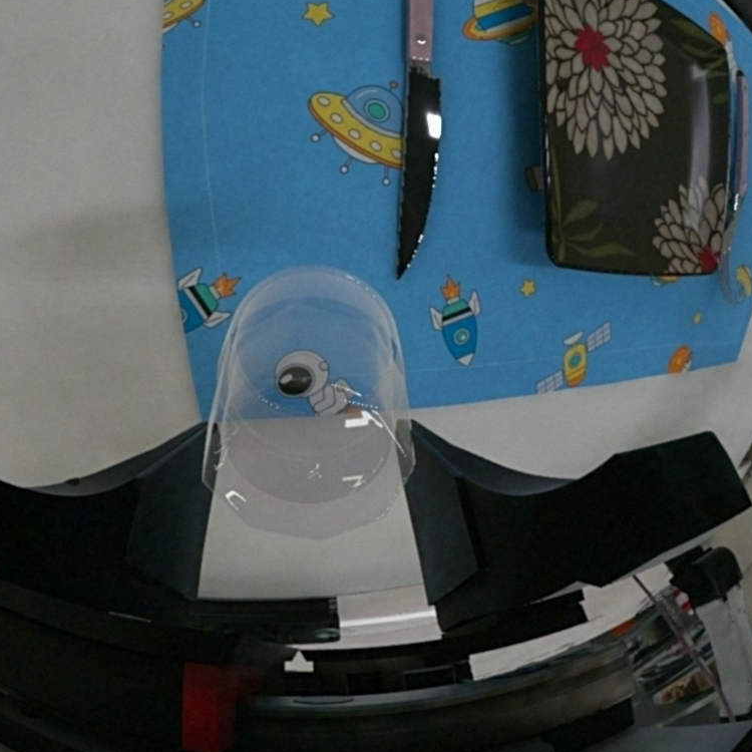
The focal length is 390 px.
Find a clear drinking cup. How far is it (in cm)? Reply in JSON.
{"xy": [295, 358], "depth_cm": 10.8}
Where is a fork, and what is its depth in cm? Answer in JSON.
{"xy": [741, 148], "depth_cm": 18.3}
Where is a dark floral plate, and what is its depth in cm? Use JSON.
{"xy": [611, 145], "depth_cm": 18.2}
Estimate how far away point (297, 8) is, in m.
0.143
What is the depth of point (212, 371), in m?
0.224
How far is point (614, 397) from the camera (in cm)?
28.4
